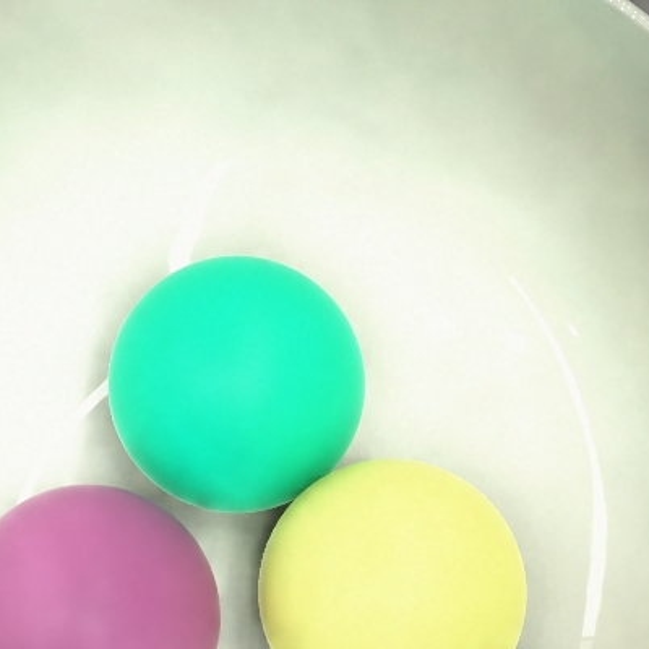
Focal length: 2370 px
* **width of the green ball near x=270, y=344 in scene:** 0.039 m.
